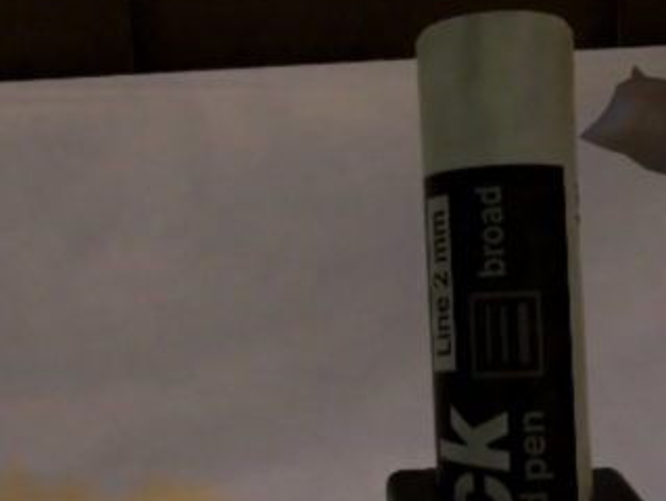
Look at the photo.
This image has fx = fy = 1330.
Query: Camera-to-black marker at 481,326 range? Tell me briefly.
Result: Looks like 5.9 inches.
Query: Would you say the surface at 514,228 is behind the surface at 297,42, depth-wise, from the camera's view?
Result: No
Query: Report the depth value at the surface at 458,111. Tell me briefly.
Result: 6.0 inches, roughly.
Query: What depth does the camera see the surface at 165,92 at? Tell me briefly.
Result: Estimated at 10.1 inches.
Query: Answer this for the image: the surface at 447,168 closer to the camera than the surface at 147,364?
Result: Yes
Query: Need depth of the surface at 170,312 from the camera. Tell me briefly.
Result: Its depth is about 10.2 inches.
Query: From the surface at 165,92, how far is the black marker at 481,326? Tell me briefly.
Result: It's about 4.9 inches.
